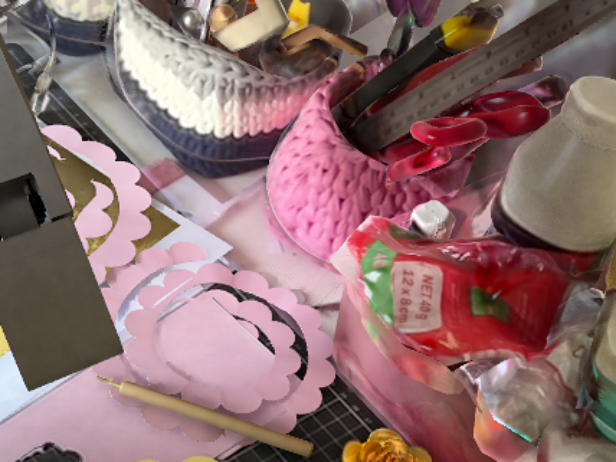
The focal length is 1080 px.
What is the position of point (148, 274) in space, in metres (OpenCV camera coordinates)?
(-0.090, 0.025, 0.622)

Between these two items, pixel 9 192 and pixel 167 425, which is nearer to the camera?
pixel 9 192

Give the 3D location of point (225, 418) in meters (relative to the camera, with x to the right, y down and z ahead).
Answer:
(-0.042, 0.095, 0.552)

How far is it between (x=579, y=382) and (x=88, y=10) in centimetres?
44.3

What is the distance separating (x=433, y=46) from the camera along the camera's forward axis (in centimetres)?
60.1

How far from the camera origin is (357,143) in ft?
2.08

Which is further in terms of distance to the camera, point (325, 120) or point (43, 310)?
point (325, 120)

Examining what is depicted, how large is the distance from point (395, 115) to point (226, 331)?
154 mm

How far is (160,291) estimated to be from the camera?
61.6cm

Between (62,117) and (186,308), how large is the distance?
18.5cm

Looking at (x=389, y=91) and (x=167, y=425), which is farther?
(x=389, y=91)

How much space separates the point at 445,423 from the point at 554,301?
84mm

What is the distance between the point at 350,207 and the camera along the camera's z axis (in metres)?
0.63

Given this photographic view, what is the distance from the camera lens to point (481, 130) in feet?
1.75

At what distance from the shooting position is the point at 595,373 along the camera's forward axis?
471mm

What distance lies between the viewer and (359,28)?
732 millimetres

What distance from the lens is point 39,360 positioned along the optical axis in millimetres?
369

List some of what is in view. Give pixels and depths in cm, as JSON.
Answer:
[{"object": "clear wrappers", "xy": [513, 382], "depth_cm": 49.7}, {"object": "pink spiral paper flower", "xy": [127, 193], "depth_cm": 67.0}, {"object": "white bottle", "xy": [547, 187], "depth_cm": 50.6}, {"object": "steel ruler", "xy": [458, 78], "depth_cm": 57.6}, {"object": "wooden quilling stick", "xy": [138, 393], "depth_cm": 55.3}]
